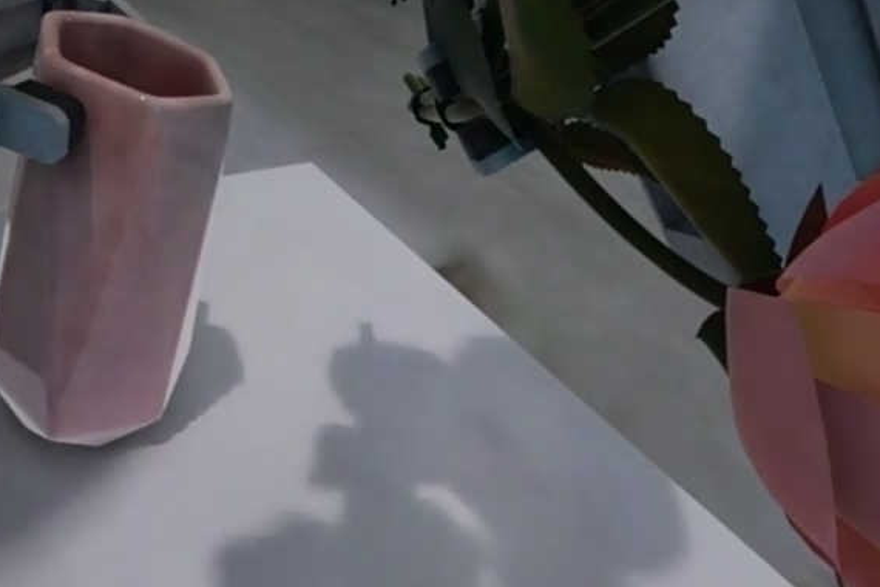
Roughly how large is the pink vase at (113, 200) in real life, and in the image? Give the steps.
True size ≈ 18.8 cm
Edge pixels: (71, 442), (144, 23)
Size in the image = √((144 − 71)² + (442 − 23)²) = 425 px
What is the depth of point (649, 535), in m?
0.38
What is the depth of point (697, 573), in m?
0.37
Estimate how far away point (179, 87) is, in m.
0.23
